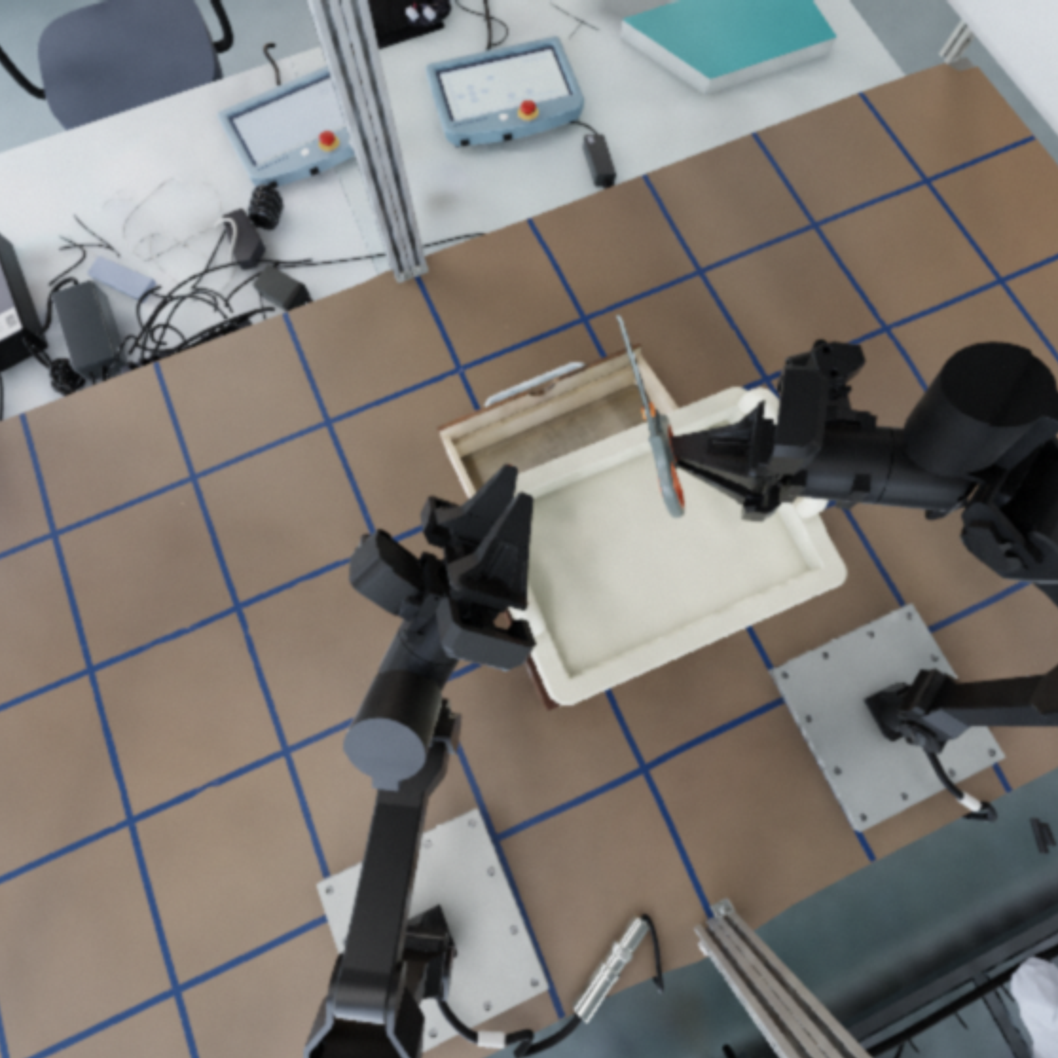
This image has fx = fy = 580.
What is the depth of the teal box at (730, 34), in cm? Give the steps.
Physical size ≈ 36.7 cm
Edge pixels: (654, 59), (817, 7)
Size in the image = √((817 - 654)² + (59 - 7)²) = 171 px
Depth = focal length × physical size / size in the image = 580 × 36.7 / 171 = 124.5 cm
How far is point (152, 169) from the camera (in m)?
1.221
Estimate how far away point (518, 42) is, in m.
1.289
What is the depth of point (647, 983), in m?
1.536
